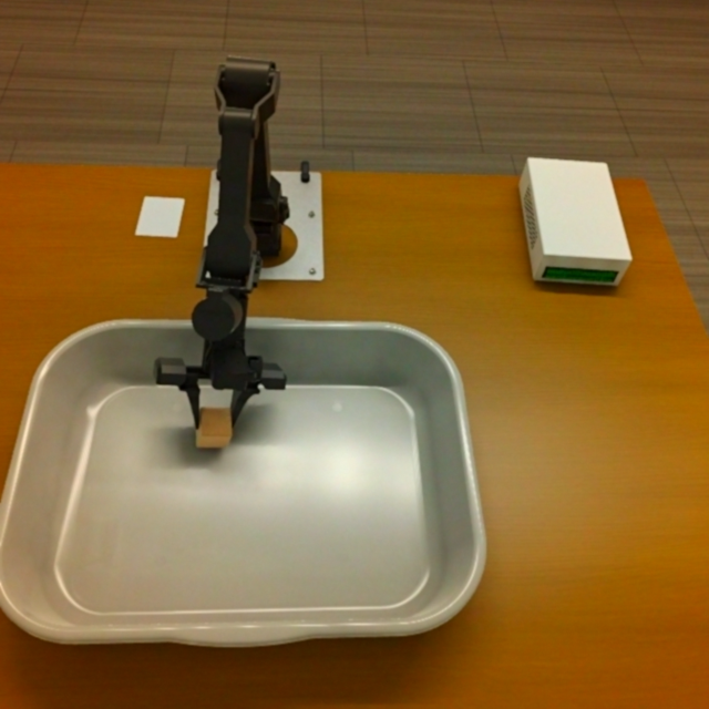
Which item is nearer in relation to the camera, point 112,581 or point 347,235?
point 112,581

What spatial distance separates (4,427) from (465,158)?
79.63 inches

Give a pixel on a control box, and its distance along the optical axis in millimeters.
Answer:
[576,229], 1317 millimeters

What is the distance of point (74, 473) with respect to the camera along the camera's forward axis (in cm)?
105.0

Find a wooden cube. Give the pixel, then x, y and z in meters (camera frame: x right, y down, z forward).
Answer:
(215, 427), at (-0.203, 0.106, 1.046)

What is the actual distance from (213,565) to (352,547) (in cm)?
19.5

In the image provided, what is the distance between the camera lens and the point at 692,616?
99.7cm

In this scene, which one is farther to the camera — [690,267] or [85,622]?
[690,267]

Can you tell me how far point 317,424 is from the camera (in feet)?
3.703

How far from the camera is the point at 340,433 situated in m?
1.122

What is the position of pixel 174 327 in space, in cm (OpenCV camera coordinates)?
(-27.5, -4.1, 109.6)

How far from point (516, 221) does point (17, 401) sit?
96.6 cm

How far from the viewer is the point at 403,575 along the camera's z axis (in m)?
1.000

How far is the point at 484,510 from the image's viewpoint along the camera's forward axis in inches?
42.02

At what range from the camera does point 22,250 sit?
4.252 ft

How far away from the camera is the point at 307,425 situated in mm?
1126

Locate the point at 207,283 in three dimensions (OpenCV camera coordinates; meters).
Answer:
(-0.201, -0.098, 0.982)

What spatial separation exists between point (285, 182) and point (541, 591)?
2.952 feet

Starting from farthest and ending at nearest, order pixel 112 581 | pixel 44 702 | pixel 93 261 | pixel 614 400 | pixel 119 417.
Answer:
pixel 93 261 > pixel 614 400 > pixel 119 417 > pixel 112 581 > pixel 44 702
